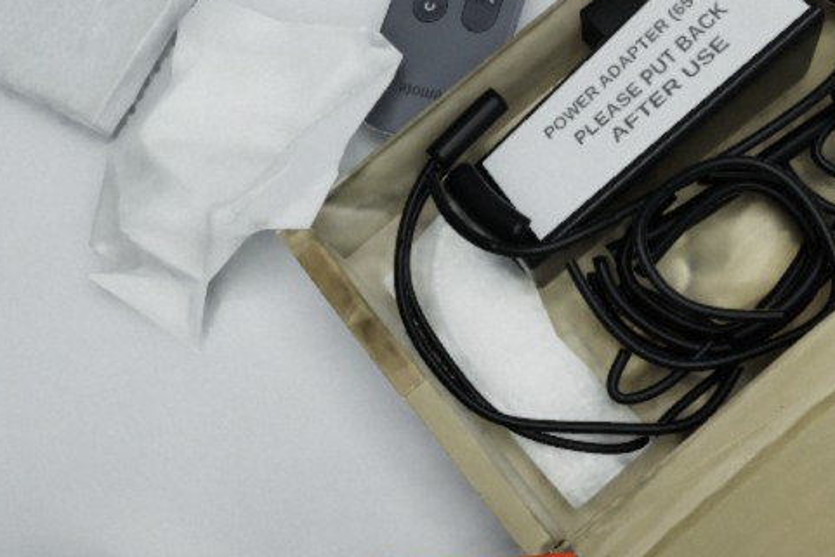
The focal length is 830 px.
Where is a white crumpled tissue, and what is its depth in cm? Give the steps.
Position in the image: (198, 157)
Endpoints: (139, 312), (302, 22)
Size in the image = sqrt((302 - 139)^2 + (312 - 22)^2) = 333 px
Physical size ≈ 11.9 cm
Depth = focal length * physical size / size in the image = 830 * 11.9 / 333 = 29.7 cm
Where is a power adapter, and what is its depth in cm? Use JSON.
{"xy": [639, 106], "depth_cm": 24.9}
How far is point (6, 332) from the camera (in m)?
0.31
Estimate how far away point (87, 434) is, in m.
0.30
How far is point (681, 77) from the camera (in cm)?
24.7
